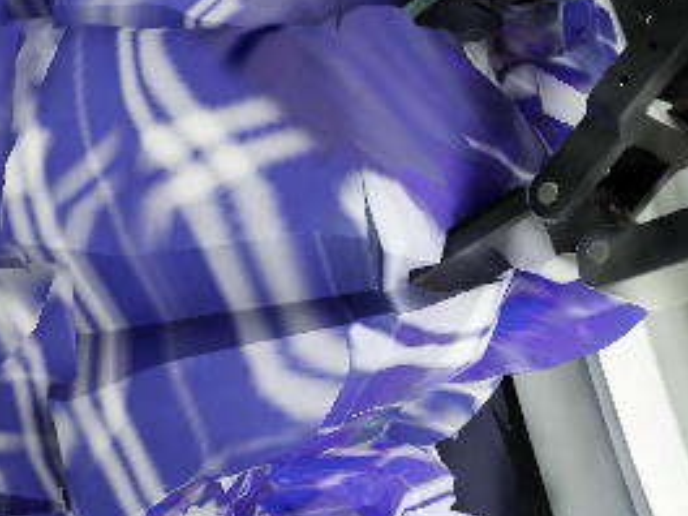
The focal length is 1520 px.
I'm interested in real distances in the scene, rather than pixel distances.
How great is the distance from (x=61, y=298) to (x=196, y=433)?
0.042 metres

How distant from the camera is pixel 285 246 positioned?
345 millimetres

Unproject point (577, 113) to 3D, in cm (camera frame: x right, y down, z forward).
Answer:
(5.9, -3.7, 38.4)

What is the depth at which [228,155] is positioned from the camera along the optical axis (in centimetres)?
34.9

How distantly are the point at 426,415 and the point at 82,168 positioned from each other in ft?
0.396

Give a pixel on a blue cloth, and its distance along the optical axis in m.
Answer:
(11, 259), 0.337 m

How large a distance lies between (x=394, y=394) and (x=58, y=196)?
9.3 centimetres

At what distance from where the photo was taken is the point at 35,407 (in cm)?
32.8

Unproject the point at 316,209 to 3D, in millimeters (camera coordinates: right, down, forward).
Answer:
(-6, -11, 342)

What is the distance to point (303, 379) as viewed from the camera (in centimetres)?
34.2

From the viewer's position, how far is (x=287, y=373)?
1.114 ft

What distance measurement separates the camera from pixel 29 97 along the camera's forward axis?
1.149ft

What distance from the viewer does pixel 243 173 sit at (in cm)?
34.7

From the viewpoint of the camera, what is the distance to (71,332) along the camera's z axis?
33.7 cm
